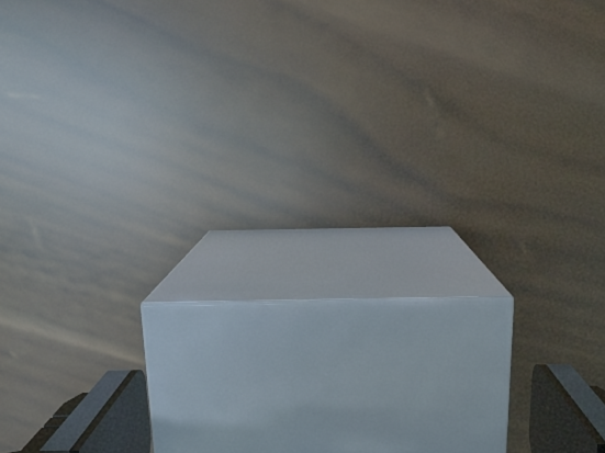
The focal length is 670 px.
[INFO] gap fingertips the spot at (254, 18): 9.6 centimeters.
